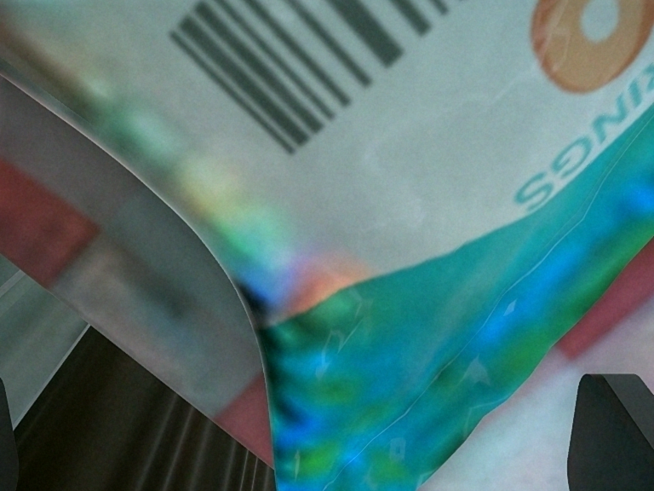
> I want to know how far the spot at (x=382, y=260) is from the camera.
93 mm
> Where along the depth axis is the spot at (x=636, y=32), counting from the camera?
84 mm
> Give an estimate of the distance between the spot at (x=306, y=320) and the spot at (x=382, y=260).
14 mm
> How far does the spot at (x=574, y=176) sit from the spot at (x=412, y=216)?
26 mm
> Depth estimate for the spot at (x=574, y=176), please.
98 mm
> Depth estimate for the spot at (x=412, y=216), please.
88 mm
